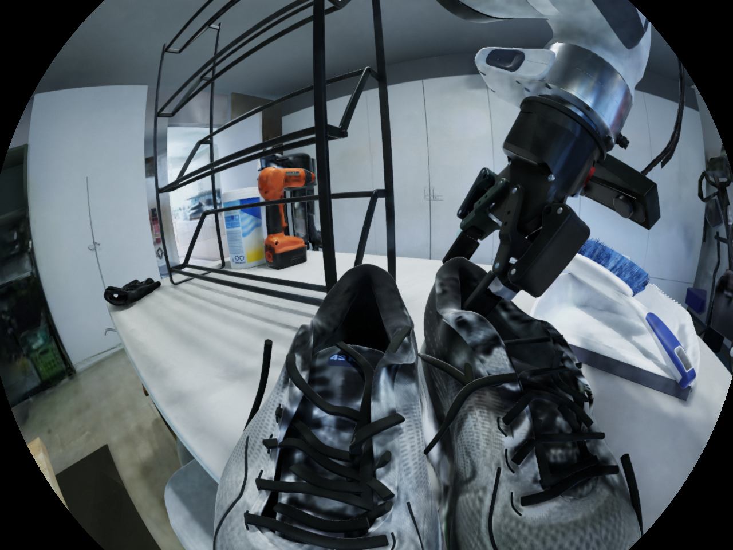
| the black wire rack near (324, 187) camera depth | 0.252 m |
| depth to the point at (283, 181) | 0.585 m |
| est. distance the point at (257, 334) to the black wire rack near (324, 187) | 0.208 m |
| further back: the point at (485, 188) or the point at (175, 344) | the point at (175, 344) |
